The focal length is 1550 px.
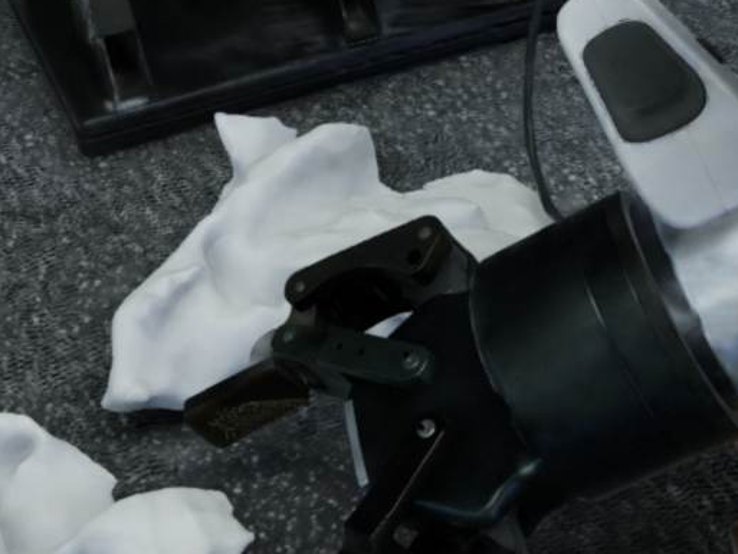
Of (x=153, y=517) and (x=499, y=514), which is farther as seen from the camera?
(x=153, y=517)

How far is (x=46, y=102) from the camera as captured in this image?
2.235 ft

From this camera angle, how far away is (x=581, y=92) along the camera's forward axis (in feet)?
2.269

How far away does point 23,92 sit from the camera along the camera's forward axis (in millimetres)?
686

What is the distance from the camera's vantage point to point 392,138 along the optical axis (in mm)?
668

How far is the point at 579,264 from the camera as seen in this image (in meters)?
0.405

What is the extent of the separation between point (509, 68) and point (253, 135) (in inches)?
6.16

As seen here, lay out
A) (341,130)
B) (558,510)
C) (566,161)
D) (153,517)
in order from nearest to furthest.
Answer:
(153,517) < (558,510) < (341,130) < (566,161)

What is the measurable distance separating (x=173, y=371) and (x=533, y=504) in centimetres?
16.6

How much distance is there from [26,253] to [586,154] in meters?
0.238

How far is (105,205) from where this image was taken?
63.6cm

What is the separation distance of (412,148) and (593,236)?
26.3 centimetres

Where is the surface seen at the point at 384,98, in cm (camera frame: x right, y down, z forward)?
(0.7, -7.9, 68.7)

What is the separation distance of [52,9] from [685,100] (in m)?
0.391

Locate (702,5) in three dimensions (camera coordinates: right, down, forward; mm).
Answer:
(157, -128, 739)

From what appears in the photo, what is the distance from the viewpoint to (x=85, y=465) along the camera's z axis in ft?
1.634

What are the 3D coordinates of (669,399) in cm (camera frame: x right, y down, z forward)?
(7.6, 3.1, 39.6)

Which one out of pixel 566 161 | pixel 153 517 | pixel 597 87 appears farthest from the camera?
pixel 566 161

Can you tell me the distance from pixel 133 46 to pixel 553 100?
186 millimetres

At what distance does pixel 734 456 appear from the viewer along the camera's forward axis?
55.1 cm

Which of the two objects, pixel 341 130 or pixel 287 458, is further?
pixel 341 130

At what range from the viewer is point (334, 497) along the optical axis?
1.756 ft

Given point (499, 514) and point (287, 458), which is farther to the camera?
point (287, 458)
